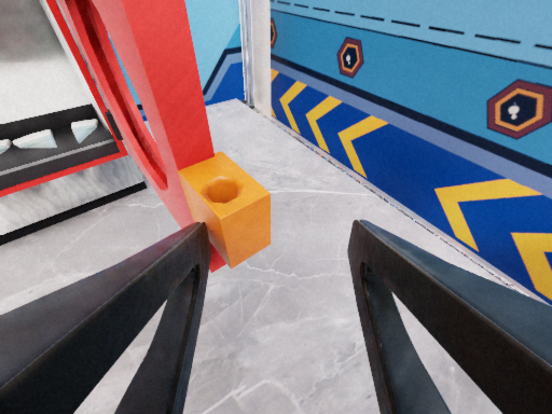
Q1. What distance separates the spot at [518, 95] from the camera? Say it as you would aloud.
A1. Two hundred twelve millimetres

Q2. Say the depth of the spot at [408, 190]. Say it as you would aloud.
A2. Three hundred thirty-eight millimetres

Q3. Check whether the distance from the camera to the spot at [78, 264] exceeds 400 millimetres.
A3. No

Q4. Does the spot at [201, 177] or the spot at [143, 188] sit farther from the camera?
A4. The spot at [143, 188]

Q5. Depth estimate for the spot at [291, 180], please. Say it as you would aloud.
A5. Three hundred twelve millimetres

Q6. Looking at this photo, what's the depth of the spot at [526, 135]? Say it as you would aloud.
A6. Two hundred seventeen millimetres

Q7. From the spot at [526, 135], how far is the spot at [201, 177]? Say it as you would aloud.
A7. Two hundred eighty-one millimetres

Q8. what's the real distance the spot at [78, 264] to the spot at [408, 190]
Say it as you would aloud.
A8. Three hundred seventy-seven millimetres

